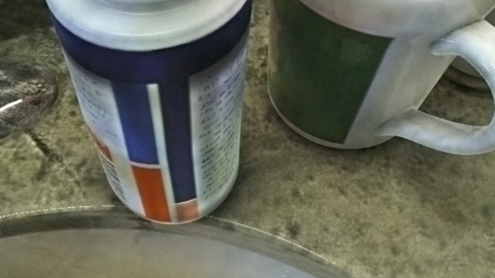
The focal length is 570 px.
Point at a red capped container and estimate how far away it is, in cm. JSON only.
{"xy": [157, 107], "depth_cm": 17.9}
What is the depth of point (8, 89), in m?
0.283
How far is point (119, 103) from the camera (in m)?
0.179
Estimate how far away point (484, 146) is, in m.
0.203
